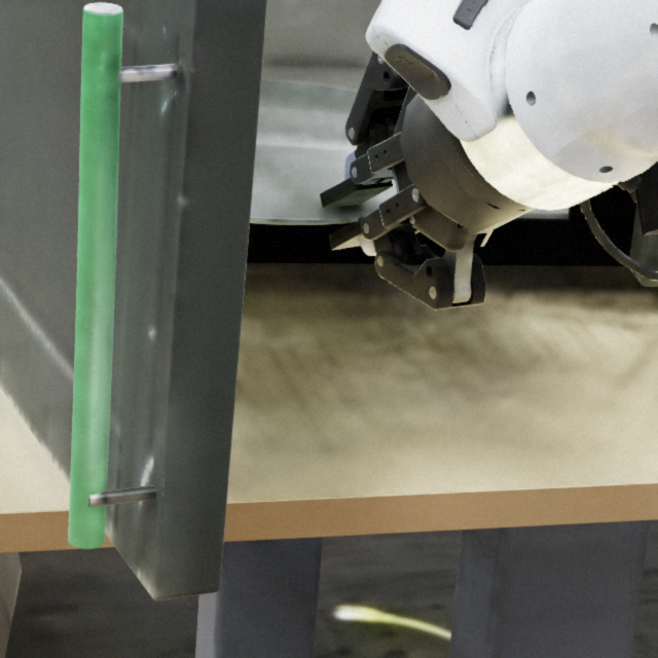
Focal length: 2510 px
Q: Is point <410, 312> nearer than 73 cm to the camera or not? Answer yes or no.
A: no
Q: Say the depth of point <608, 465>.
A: It's roughly 112.6 cm from the lens.
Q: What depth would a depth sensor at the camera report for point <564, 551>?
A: Maybe 125.5 cm.
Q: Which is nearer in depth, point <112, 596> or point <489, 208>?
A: That would be point <489, 208>.
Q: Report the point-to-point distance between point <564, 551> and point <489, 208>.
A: Somewhere around 21.8 cm.
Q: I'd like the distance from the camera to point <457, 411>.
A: That's 116.9 cm.
